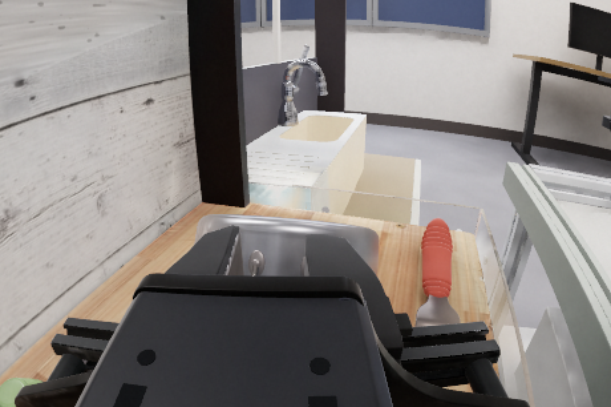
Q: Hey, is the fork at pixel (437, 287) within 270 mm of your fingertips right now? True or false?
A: true
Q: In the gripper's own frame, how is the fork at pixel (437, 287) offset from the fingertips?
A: right by 89 mm, then down by 62 mm, then forward by 70 mm
